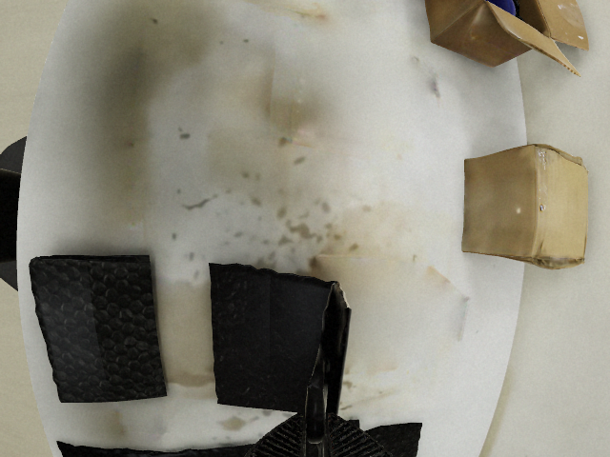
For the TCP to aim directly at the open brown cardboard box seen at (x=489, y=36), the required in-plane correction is 21.1 cm right and 32.4 cm up.
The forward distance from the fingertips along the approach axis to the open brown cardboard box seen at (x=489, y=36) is 15.1 cm.
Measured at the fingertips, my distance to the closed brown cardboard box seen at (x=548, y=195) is 27.6 cm.
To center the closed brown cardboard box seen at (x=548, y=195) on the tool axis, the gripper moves 22.2 cm right and 13.1 cm up.
